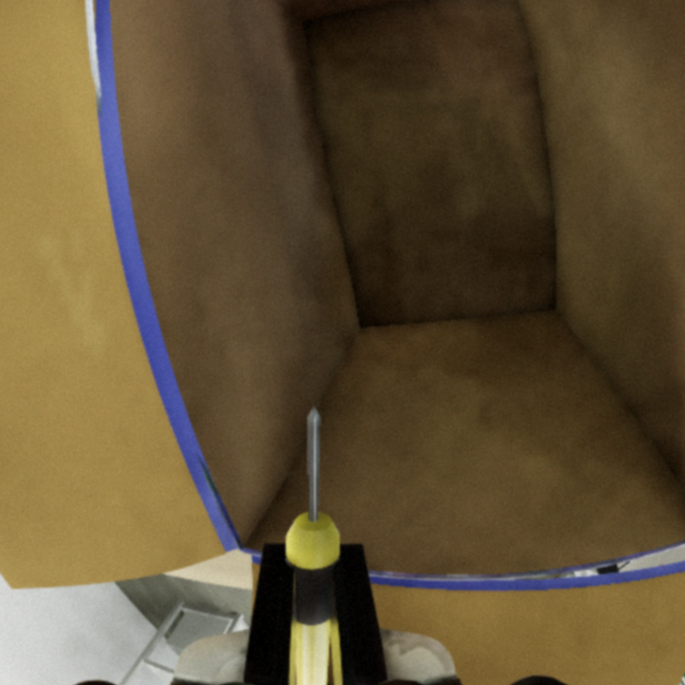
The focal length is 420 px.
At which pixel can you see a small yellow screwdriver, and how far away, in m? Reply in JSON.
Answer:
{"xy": [307, 539], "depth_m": 0.076}

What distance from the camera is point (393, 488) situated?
0.157m

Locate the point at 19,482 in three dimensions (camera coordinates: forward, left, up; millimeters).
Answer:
(92, 92, -46)

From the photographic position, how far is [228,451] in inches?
4.96

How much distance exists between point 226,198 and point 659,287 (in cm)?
17.9

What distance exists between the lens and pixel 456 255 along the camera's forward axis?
0.292 meters

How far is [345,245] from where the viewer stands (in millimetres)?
305

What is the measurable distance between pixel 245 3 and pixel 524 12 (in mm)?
194

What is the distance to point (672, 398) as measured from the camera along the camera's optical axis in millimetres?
131

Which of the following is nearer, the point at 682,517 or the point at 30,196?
the point at 30,196

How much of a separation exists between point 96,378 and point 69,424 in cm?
1.7

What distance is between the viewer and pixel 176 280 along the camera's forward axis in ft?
0.361

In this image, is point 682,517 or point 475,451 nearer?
point 682,517

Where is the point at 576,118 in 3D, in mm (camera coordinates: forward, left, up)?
(190, -140, 123)

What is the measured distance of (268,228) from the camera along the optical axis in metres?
0.174

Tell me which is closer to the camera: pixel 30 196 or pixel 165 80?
pixel 30 196

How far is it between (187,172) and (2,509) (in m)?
0.124

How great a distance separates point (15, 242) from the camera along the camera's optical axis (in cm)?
7.9
